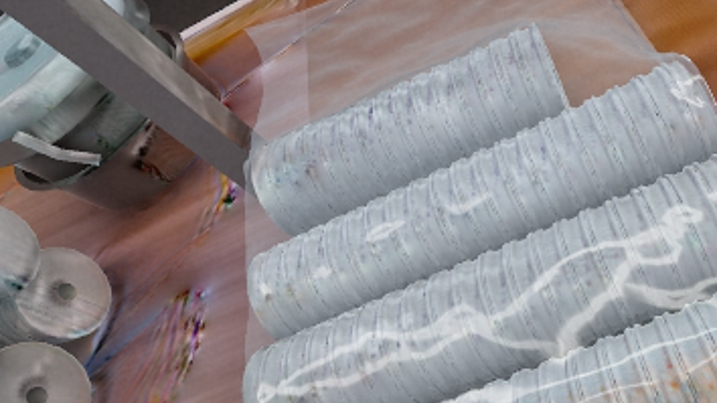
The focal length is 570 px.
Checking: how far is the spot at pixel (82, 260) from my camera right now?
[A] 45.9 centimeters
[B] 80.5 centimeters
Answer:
A
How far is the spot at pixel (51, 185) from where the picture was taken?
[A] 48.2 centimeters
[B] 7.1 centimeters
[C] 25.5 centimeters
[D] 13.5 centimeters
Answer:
A
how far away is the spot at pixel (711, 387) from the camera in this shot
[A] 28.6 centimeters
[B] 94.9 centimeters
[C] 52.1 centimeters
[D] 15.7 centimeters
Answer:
D
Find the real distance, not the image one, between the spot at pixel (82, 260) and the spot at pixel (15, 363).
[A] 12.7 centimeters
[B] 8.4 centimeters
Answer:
B
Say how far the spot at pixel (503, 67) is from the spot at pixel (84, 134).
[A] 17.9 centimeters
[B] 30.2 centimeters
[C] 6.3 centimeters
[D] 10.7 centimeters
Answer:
B
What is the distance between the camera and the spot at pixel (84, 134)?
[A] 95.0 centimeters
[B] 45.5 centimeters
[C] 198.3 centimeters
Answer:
B
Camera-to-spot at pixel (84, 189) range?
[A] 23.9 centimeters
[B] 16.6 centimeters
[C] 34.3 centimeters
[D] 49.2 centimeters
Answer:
D
